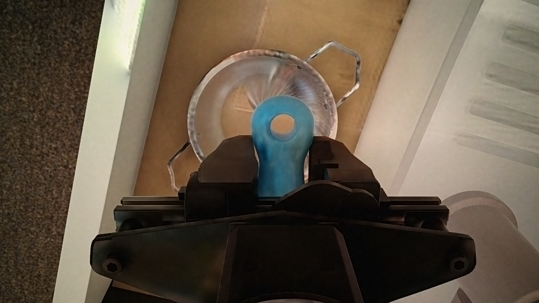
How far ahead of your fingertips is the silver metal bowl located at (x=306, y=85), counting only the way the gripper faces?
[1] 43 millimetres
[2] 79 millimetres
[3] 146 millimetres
3
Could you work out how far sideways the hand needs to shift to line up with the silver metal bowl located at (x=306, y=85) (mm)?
Right 20 millimetres.
